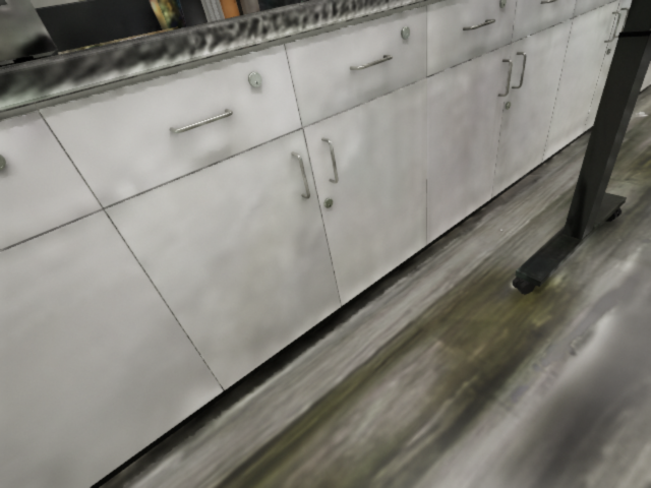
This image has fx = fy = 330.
From end to end, how long is the drawer located at column 152, row 118?
Answer: 0.397 metres.
Checking: how far is the drawer located at column 152, row 118 from my camera right now?
Answer: About 0.530 metres.
